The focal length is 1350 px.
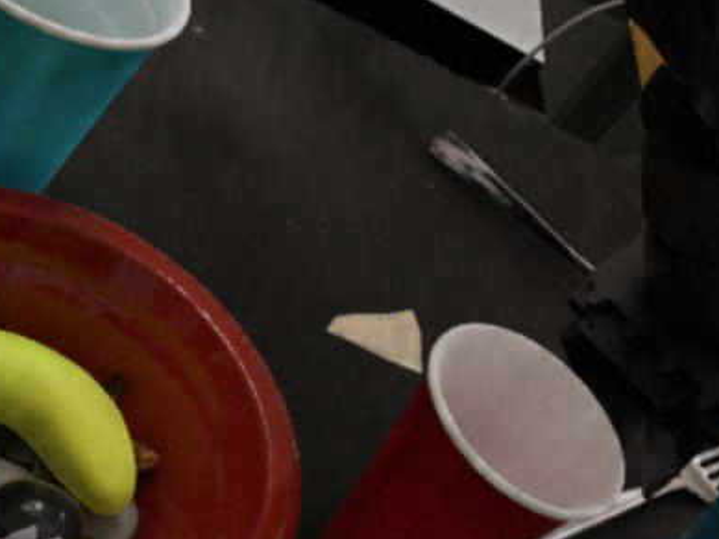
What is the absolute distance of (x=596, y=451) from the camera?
45.9 centimetres

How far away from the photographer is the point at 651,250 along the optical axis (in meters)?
0.475

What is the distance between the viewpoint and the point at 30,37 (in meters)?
0.417

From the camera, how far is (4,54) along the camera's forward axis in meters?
0.422

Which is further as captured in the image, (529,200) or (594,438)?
(529,200)

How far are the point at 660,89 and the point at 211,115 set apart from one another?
0.880 ft

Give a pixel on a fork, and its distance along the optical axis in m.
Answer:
(453,148), 0.719 m

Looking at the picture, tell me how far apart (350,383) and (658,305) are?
0.444 ft

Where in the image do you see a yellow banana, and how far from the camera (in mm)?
(60, 431), 415 mm

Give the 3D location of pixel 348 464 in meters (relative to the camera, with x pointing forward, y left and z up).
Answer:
(0.528, 0.004, -0.077)

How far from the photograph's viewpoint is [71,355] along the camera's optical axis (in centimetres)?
46.7

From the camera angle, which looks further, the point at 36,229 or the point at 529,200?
the point at 529,200

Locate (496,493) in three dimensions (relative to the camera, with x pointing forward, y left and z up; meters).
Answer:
(0.415, -0.042, -0.069)

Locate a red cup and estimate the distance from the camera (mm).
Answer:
[457, 503], 425 mm

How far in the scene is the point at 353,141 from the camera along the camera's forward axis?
2.281 ft

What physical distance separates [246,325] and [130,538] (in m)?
0.139

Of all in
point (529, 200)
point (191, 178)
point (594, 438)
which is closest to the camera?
point (594, 438)

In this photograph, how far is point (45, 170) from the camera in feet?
1.564

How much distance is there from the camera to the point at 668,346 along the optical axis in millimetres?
500

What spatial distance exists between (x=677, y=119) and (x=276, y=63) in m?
0.321

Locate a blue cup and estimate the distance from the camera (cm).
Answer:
(15, 80), 43.0 cm
